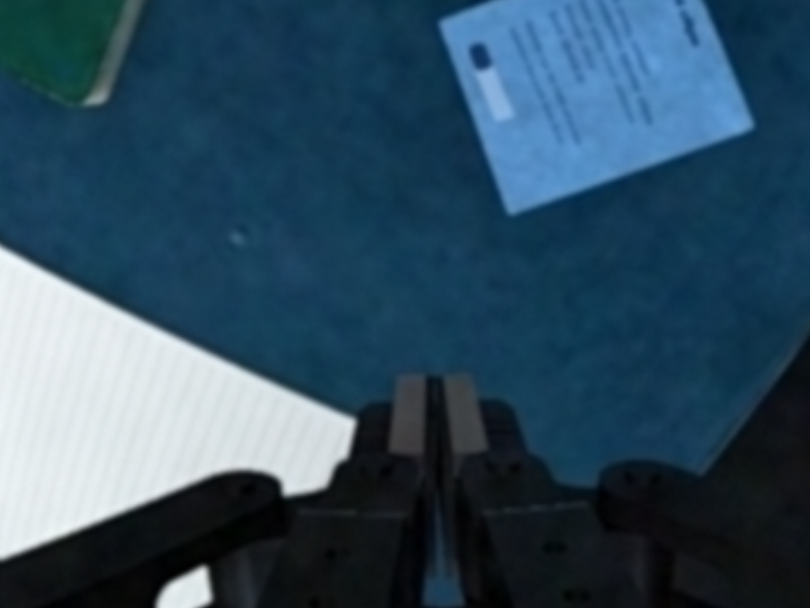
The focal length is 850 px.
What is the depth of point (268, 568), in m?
0.100
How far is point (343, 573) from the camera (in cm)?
7.6
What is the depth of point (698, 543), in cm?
9.2
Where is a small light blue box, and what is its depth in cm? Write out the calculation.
Pixel: (608, 75)
Edge pixels: (474, 117), (715, 30)
Apparent size = sqrt((715 - 474)**2 + (117 - 30)**2) = 256 px
Actual size ~ 8.9 cm
Distance = focal length * actual size / apparent size = 850 * 8.9 / 256 = 29.6 cm
